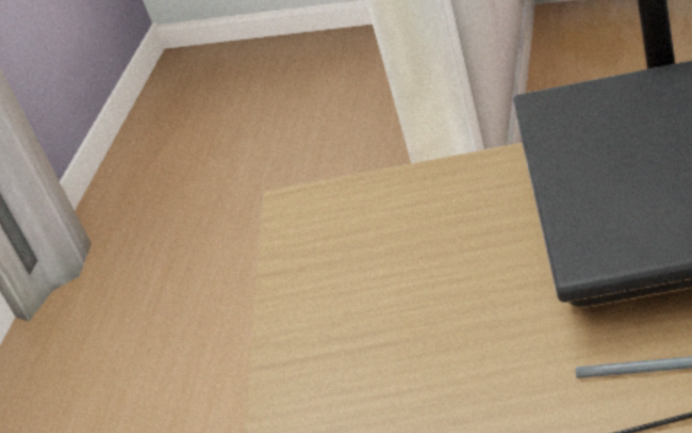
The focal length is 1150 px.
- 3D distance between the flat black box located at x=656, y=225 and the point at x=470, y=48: 1.2 meters
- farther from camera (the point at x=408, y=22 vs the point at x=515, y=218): The point at x=408, y=22
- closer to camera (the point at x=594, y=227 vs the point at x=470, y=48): The point at x=594, y=227
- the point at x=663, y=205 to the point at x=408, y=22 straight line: 0.9 meters
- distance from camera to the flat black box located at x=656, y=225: 1.3 meters
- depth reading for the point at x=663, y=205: 1.3 meters
